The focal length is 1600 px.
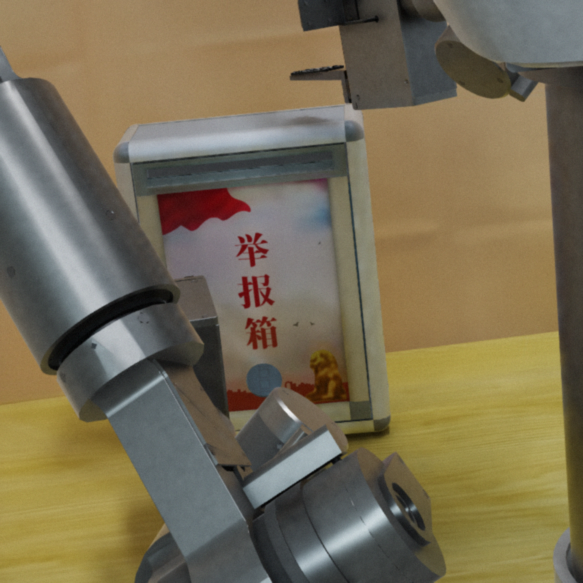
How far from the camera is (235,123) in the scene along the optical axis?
4.567ft

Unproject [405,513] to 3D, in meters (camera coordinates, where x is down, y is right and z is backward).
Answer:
(0.093, 0.048, -0.670)

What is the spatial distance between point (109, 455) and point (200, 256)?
211 mm

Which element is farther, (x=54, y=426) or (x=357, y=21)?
(x=54, y=426)

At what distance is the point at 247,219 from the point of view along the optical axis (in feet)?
4.483

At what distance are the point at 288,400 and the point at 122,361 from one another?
1.004ft

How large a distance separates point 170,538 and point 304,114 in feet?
2.167

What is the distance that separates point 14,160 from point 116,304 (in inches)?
3.15

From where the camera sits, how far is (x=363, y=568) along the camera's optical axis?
656 millimetres

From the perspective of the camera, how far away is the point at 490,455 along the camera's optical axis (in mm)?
1358

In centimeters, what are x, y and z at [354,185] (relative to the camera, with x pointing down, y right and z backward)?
(-9.0, 5.4, -135.1)

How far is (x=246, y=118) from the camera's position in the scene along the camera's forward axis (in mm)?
1410

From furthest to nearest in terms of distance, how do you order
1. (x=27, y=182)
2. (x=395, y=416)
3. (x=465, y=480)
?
(x=395, y=416), (x=465, y=480), (x=27, y=182)

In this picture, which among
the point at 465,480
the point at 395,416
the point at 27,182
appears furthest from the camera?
the point at 395,416

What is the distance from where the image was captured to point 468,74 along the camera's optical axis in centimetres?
106.9

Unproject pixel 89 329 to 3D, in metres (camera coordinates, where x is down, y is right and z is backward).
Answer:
(0.017, -0.089, -0.707)

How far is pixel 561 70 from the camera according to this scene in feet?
2.417

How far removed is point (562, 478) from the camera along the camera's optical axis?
1.300 m

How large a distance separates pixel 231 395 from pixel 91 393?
0.718m

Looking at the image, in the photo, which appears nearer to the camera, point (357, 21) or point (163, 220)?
point (357, 21)

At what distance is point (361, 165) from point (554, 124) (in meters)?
0.574

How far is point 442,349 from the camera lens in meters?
1.620

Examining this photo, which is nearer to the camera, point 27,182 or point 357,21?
point 27,182
